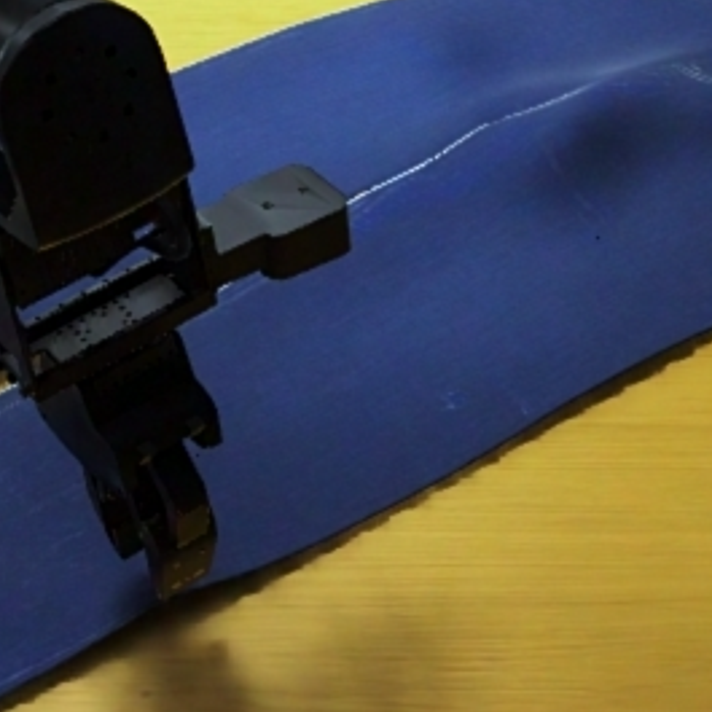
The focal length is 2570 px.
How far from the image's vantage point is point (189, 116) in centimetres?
166.0

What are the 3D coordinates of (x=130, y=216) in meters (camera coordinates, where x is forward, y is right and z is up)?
(1.146, -0.100, 0.062)

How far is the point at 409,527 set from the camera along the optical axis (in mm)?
1352

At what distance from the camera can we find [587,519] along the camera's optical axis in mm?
1348

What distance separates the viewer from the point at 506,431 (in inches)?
55.08

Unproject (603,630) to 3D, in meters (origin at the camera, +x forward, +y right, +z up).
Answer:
(1.285, 0.123, -0.136)

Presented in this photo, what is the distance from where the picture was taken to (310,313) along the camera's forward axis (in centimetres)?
149.0

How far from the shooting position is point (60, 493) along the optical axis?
1.38 meters

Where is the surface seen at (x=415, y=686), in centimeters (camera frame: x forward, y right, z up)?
(126.3, 2.9, -16.0)

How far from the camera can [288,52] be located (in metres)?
1.72

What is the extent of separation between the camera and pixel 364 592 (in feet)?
4.32

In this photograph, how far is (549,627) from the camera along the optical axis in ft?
4.23
